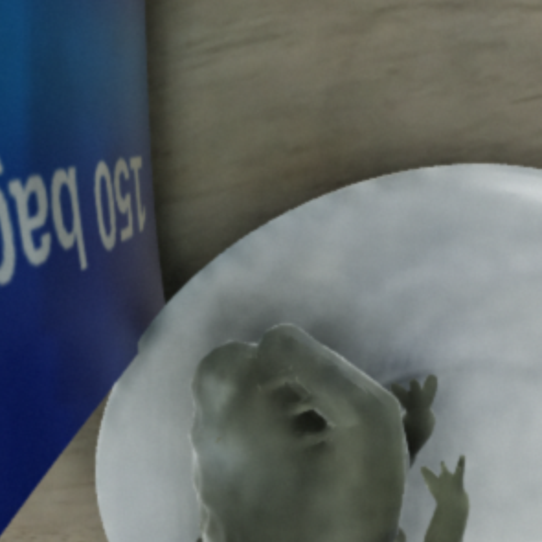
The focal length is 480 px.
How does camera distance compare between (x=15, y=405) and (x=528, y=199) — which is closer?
(x=15, y=405)

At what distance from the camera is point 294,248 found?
0.084 metres

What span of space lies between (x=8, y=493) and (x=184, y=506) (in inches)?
3.02

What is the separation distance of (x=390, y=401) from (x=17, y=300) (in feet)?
0.194

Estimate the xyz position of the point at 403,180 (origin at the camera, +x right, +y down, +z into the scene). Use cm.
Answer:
(2.2, -1.5, 7.7)

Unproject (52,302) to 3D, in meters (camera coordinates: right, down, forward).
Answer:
(-0.030, 0.004, 0.061)

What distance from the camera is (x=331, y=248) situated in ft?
0.281

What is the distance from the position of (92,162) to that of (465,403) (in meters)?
0.096

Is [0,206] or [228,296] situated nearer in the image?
[0,206]

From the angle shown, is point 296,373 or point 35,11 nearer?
point 35,11

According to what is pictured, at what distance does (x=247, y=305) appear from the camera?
0.091 m

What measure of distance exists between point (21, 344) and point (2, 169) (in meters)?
0.021

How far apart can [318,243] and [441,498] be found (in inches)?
1.86

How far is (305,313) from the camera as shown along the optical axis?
3.74 inches

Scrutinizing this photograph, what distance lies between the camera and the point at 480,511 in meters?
0.116

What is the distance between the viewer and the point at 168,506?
0.112 metres

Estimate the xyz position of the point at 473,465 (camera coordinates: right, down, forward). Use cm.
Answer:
(5.3, 5.0, 11.1)

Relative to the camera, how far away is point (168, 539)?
115 mm

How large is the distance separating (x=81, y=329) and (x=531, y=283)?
85 millimetres

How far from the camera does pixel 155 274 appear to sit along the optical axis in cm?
10.4

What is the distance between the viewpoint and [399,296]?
0.308ft
